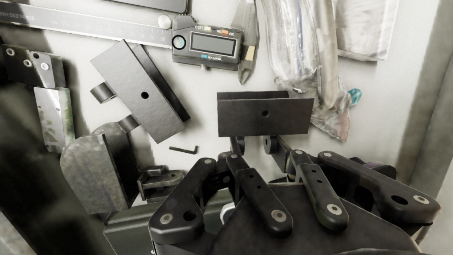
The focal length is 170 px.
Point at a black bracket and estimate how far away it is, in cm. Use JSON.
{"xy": [236, 110], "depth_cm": 12.9}
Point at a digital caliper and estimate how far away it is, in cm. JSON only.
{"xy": [184, 38], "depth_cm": 14.1}
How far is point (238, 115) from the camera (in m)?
0.131
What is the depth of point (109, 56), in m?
0.123
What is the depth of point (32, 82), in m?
0.142
